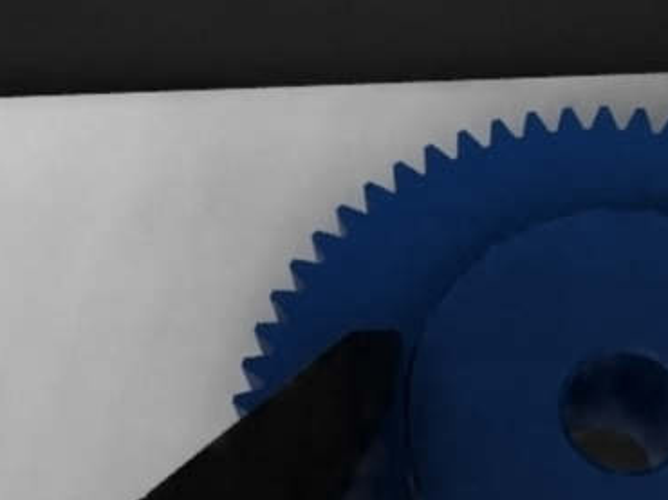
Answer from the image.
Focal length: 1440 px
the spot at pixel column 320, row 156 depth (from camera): 6 inches
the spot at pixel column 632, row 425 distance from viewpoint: 5 inches
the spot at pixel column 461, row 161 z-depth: 5 inches
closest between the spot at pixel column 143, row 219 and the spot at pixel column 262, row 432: The spot at pixel column 262, row 432
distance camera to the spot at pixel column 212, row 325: 6 inches
